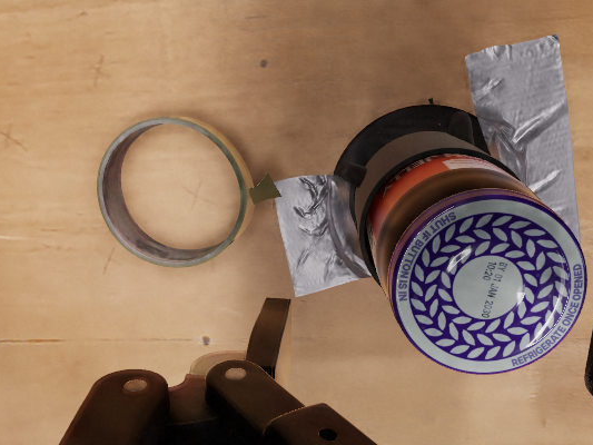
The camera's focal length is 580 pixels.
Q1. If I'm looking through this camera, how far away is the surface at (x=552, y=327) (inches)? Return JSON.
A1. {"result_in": 7.8}

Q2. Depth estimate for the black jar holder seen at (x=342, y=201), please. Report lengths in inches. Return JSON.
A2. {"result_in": 12.7}

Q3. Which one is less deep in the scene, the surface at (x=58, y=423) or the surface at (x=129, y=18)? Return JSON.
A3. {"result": "surface at (x=129, y=18)"}

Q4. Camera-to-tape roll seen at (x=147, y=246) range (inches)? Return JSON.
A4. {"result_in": 13.0}

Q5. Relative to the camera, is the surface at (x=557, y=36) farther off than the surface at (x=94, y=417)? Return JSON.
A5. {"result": true}

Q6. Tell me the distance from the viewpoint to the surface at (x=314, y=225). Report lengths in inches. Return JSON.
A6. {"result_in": 13.2}

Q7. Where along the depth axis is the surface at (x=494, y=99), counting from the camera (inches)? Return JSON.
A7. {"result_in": 12.2}

